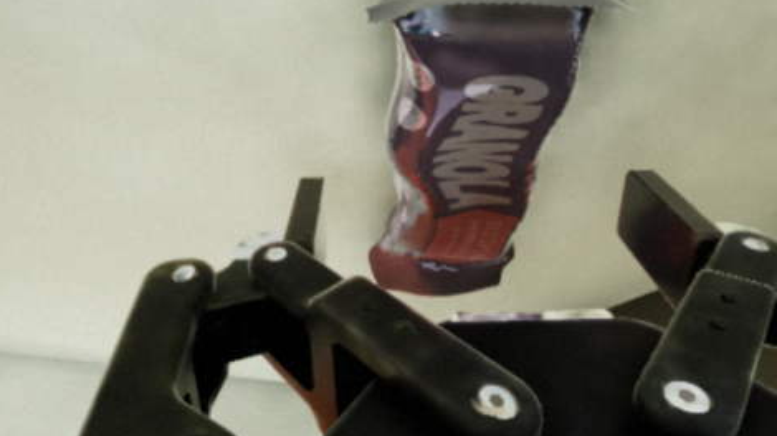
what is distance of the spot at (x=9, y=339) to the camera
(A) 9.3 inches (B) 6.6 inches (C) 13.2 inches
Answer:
(C) 13.2 inches
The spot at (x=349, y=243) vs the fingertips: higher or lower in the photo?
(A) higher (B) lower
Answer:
(B) lower
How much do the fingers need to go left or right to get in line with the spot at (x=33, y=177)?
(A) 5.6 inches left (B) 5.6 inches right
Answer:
(A) 5.6 inches left
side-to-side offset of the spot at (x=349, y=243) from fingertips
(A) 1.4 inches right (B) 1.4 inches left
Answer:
(B) 1.4 inches left
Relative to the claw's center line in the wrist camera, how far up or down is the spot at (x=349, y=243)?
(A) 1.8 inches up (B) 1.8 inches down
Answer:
(B) 1.8 inches down
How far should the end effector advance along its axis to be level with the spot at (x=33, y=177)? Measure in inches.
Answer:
0.4 inches.
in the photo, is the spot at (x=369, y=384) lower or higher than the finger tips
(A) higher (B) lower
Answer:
(B) lower
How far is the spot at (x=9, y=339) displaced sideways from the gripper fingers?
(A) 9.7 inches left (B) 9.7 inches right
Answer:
(A) 9.7 inches left
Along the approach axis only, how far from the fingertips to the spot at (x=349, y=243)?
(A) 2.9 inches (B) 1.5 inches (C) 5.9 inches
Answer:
(B) 1.5 inches
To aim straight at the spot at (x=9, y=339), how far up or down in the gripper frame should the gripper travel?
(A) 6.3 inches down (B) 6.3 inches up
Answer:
(A) 6.3 inches down
